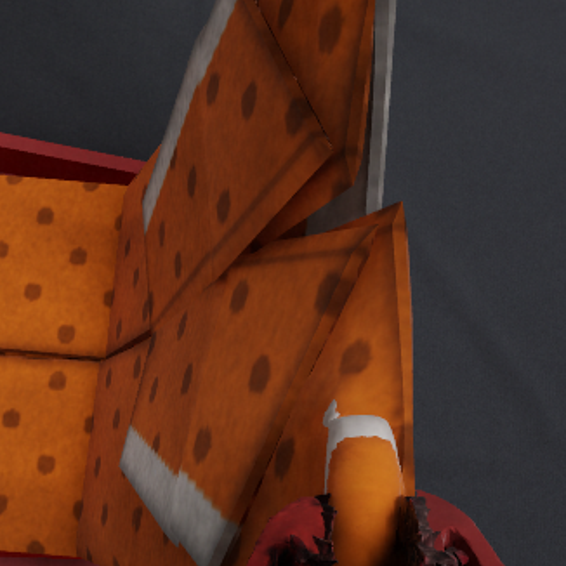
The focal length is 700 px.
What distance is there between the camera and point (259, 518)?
0.138 m

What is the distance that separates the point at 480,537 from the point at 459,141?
0.477 metres

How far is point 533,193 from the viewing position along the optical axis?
533 mm

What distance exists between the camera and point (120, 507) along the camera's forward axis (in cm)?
24.0

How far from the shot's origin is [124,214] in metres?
0.322

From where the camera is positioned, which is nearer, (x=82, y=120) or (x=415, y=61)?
(x=82, y=120)

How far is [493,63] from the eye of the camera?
1.809 ft

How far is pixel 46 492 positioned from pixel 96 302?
85 mm

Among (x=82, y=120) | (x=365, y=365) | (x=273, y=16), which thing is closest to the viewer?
(x=365, y=365)

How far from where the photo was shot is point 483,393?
477mm

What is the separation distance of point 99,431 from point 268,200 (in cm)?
16.5

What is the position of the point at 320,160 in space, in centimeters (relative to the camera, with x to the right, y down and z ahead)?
(0.7, -2.4, 14.0)

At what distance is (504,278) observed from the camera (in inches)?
19.91

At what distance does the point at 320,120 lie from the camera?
146 mm

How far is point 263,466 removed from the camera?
140 millimetres

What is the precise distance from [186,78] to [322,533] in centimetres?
16.3

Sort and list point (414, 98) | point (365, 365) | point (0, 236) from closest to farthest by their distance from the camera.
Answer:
point (365, 365), point (0, 236), point (414, 98)

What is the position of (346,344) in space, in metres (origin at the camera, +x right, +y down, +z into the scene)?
(0.012, 0.012, 0.130)

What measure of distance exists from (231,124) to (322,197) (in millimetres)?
44

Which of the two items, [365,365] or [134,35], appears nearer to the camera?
[365,365]

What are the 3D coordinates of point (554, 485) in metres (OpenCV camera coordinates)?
(0.192, 0.143, 0.475)

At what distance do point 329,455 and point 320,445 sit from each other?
12 millimetres
